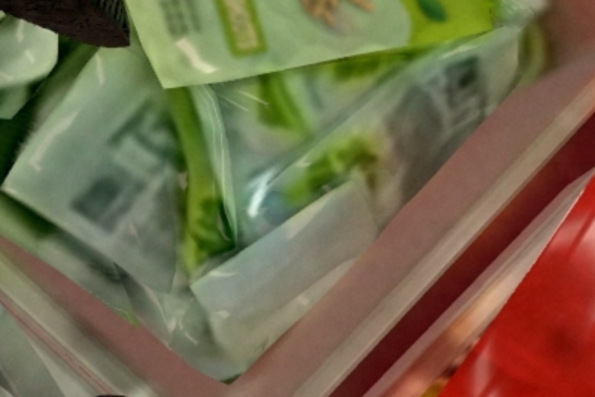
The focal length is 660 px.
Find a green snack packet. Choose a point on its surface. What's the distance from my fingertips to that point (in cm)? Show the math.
Where the fingertips would meet: at (148, 223), depth ≈ 19.6 cm
Green snack packet: at (382, 121), depth ≈ 33.1 cm
Ahead = object depth - fingertip depth = 33.1 - 19.6 = 13.5 cm
Right of the fingertips ≈ 6.7 cm
Down from the fingertips ≈ -5.6 cm
Total distance = √(ahead² + right² + down²) = √(13.5² + 6.7² + (-5.6)²) = 16.1 cm
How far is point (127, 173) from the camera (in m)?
0.280
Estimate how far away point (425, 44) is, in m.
0.335
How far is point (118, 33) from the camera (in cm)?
16.2
